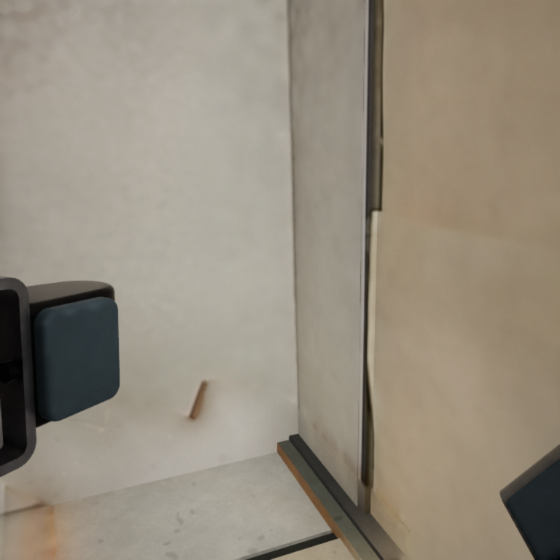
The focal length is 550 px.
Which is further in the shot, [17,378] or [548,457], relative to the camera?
[548,457]

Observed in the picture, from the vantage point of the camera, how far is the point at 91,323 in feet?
0.354

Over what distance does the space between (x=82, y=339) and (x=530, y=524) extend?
0.100 meters

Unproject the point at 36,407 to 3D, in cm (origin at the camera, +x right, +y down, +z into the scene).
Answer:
(-4.5, 2.4, 10.2)

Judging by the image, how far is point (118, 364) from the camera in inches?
4.55

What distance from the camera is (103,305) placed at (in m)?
0.110

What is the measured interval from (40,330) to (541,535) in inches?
4.22

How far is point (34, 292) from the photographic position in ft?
0.359

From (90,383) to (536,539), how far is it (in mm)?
97

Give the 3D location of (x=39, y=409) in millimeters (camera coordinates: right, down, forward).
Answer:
(-45, 24, 102)

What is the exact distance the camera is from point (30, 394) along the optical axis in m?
0.101

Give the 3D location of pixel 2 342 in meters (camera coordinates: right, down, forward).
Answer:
(-0.051, 0.011, 0.101)

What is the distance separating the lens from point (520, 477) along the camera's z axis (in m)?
0.129

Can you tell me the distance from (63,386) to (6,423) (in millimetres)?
13

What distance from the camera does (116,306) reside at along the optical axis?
4.46 inches

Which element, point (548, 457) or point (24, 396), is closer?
point (24, 396)

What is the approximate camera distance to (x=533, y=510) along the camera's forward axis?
0.388ft

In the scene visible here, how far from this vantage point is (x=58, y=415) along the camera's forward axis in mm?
103

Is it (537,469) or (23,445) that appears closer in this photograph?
(23,445)
